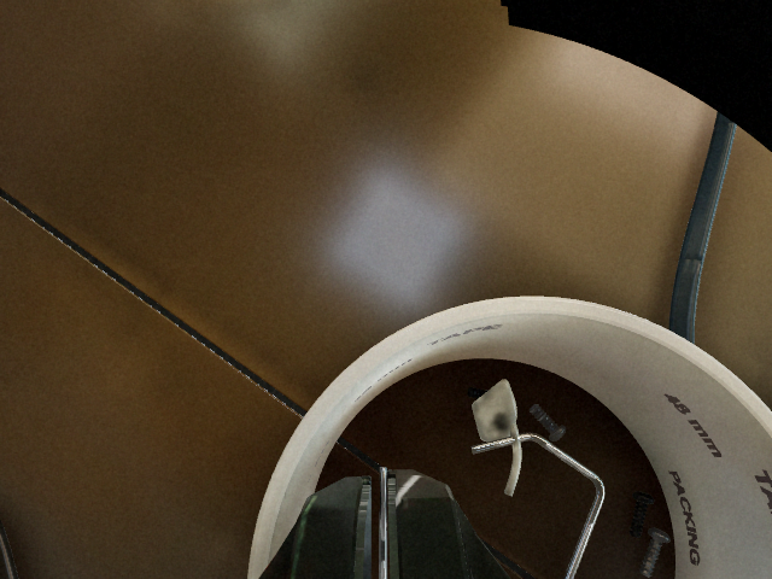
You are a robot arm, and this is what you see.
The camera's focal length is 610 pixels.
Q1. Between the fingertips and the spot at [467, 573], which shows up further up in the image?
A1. the fingertips

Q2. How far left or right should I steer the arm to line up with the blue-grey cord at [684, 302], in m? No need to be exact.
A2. 0.07 right

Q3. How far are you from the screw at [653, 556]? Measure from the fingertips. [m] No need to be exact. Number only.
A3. 0.06

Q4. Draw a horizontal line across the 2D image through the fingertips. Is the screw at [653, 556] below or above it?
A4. below

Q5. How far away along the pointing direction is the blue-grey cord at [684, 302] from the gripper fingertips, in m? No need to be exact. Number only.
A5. 0.03

